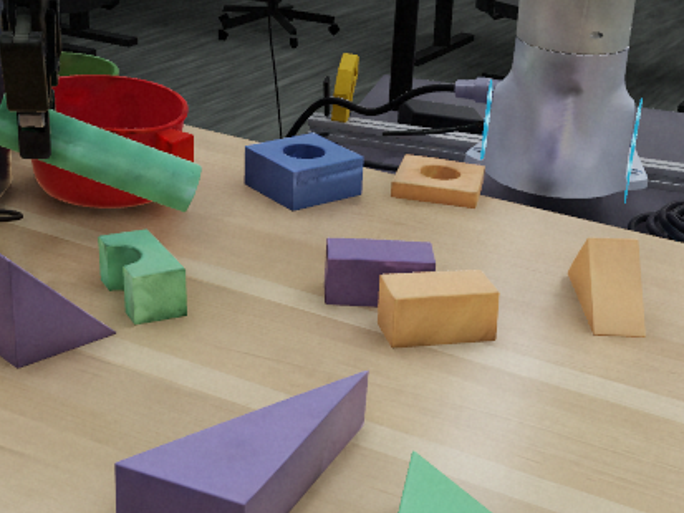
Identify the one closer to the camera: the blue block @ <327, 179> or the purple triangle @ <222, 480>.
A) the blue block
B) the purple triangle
B) the purple triangle
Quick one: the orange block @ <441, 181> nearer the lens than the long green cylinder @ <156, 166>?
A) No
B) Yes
A) No
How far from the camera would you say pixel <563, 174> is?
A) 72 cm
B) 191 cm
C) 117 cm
C) 117 cm
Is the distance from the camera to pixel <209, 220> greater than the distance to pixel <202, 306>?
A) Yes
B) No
A) Yes
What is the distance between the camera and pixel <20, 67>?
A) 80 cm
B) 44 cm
A) 80 cm
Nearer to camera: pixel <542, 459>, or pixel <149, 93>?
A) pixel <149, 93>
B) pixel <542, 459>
B) pixel <542, 459>
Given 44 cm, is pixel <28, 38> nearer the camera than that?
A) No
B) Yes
A) No
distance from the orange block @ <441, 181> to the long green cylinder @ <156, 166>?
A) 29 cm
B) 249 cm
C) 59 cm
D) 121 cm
A) 29 cm
